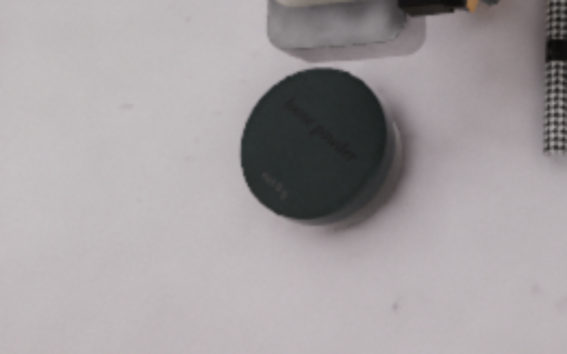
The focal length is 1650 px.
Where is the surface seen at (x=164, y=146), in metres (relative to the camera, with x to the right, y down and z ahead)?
(-0.050, -0.013, 0.704)

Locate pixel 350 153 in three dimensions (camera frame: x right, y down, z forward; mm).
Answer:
(26, -9, 633)

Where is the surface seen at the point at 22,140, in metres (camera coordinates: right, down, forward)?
(-0.114, -0.016, 0.735)

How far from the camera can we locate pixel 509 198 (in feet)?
2.074

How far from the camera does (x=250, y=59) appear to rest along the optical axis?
698 mm

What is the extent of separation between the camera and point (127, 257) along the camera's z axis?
696mm

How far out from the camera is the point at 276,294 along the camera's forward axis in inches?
26.06

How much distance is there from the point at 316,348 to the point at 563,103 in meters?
0.136

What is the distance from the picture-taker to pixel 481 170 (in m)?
0.640

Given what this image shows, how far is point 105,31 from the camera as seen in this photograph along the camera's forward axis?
2.405 ft

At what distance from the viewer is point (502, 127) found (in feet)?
2.105

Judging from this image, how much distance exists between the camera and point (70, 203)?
2.345 ft

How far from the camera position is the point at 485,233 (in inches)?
24.89
